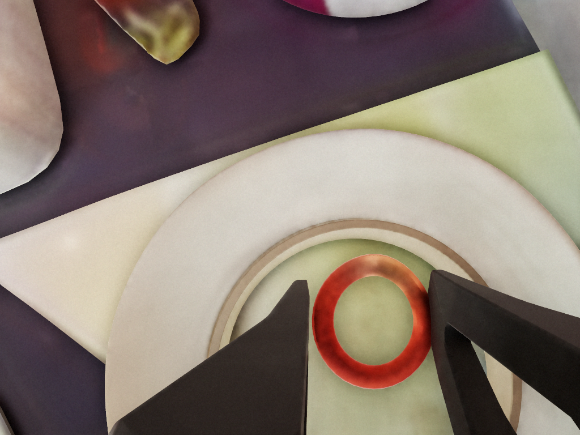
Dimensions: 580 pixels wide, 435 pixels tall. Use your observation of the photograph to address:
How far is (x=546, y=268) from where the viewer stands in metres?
0.14

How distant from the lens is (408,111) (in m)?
0.17

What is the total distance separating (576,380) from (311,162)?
0.10 meters

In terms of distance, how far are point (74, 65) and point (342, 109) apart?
0.10 meters

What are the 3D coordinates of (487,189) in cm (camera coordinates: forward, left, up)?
(14.1, -5.8, 0.8)

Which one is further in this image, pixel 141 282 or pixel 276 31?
pixel 276 31

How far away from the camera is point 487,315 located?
8.7 cm

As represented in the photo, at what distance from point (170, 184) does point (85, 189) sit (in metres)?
0.03

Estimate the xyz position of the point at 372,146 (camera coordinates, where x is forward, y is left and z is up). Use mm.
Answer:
(144, -25, 21)

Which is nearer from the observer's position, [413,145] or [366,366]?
[366,366]

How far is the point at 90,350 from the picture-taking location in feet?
0.51

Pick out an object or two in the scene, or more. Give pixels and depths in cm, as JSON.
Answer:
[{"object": "red plastic ring", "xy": [410, 286], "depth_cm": 12.1}]

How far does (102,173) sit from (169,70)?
0.146ft

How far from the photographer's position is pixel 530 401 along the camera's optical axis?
129mm

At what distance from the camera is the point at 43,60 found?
16.5 cm

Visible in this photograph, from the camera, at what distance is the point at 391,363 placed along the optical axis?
11.8 cm

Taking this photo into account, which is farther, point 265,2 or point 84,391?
point 265,2

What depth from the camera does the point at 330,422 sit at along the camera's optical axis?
0.481ft
